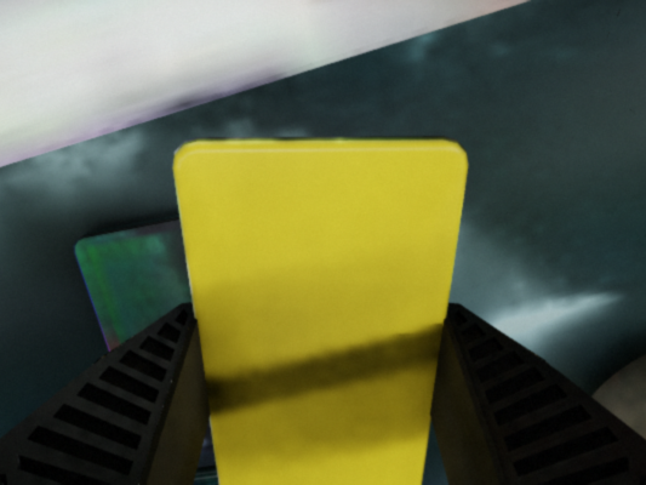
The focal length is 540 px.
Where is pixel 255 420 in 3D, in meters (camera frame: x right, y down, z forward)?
(-0.015, 0.040, 0.121)

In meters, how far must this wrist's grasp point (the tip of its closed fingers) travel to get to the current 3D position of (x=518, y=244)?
0.091

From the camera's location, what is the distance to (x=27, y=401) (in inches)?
7.80

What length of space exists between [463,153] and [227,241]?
4.4cm

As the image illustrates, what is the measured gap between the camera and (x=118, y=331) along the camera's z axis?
0.597 ft

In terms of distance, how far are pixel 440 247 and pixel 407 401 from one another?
0.129 feet

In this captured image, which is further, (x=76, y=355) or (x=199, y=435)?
(x=76, y=355)

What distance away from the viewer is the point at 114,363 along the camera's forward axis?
0.317 feet

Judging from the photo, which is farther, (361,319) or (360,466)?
(360,466)

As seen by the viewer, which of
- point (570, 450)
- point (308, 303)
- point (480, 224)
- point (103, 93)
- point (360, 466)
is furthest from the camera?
point (480, 224)

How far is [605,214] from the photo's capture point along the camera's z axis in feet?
0.582

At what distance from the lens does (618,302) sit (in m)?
0.187

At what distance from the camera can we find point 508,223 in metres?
0.178

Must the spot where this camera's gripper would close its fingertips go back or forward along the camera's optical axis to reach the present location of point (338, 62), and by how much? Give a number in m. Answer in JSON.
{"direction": "forward", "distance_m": 0.041}

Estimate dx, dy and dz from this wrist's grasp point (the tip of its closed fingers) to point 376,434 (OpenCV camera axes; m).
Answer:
(0.013, 0.021, 0.002)

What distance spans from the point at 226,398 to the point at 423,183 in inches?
2.49

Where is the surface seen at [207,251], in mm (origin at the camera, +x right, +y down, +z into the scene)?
(-21, 2, 99)

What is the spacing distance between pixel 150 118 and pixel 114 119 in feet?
0.035

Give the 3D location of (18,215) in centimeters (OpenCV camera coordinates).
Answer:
(-10.0, -0.9, 17.6)

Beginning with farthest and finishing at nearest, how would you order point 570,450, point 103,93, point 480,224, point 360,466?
1. point 480,224
2. point 103,93
3. point 360,466
4. point 570,450

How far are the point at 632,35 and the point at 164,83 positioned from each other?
138mm

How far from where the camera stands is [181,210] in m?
0.095

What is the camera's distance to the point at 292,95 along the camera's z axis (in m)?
0.165

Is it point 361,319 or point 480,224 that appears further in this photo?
point 480,224

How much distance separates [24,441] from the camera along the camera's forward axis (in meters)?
0.082

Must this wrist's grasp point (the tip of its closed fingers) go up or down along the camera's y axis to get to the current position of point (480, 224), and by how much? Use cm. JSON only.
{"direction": "up", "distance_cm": 2.9}
